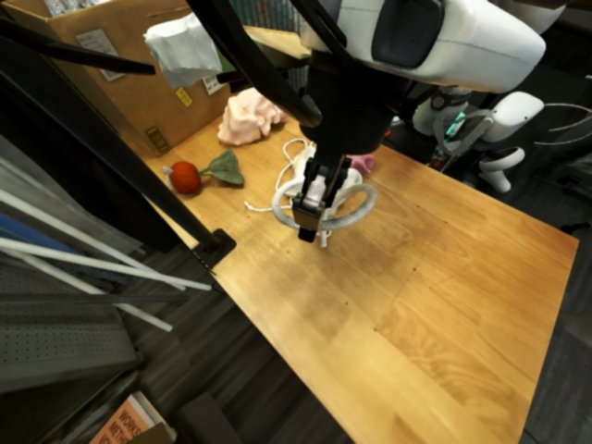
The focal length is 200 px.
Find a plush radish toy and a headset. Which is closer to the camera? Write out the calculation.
Plush radish toy: at (182, 178), depth: about 48.8 cm
Headset: at (493, 128), depth: about 55.7 cm
Comparison: 48.8 < 55.7
Closer to the camera: plush radish toy
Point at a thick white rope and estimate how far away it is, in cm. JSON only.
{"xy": [366, 189], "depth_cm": 28.0}
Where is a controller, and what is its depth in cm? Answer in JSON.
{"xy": [496, 173], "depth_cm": 62.2}
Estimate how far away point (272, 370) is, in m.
1.046
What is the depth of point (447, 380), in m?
0.323
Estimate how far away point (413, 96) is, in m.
0.981
